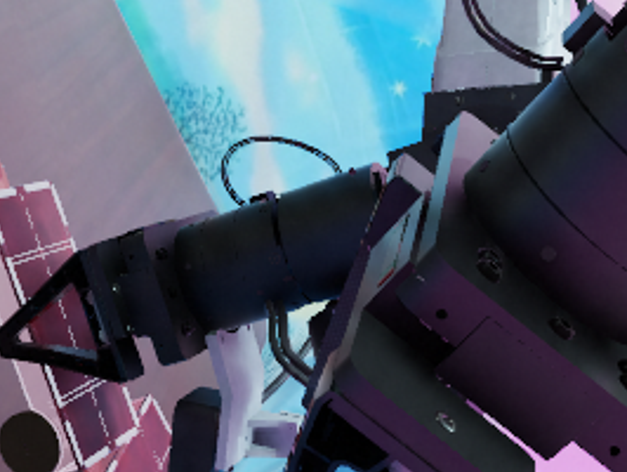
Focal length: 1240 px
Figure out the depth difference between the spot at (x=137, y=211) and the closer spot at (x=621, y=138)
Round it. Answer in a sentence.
It's 30 inches farther away.
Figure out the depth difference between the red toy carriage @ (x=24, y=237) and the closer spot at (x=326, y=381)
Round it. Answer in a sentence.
It's 15 inches farther away.
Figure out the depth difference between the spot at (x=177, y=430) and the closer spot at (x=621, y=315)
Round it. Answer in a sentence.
It's 13 inches farther away.
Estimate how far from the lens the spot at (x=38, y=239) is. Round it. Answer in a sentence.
Its depth is about 26 inches.
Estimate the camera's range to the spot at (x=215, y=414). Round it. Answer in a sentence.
It's 24 inches away.
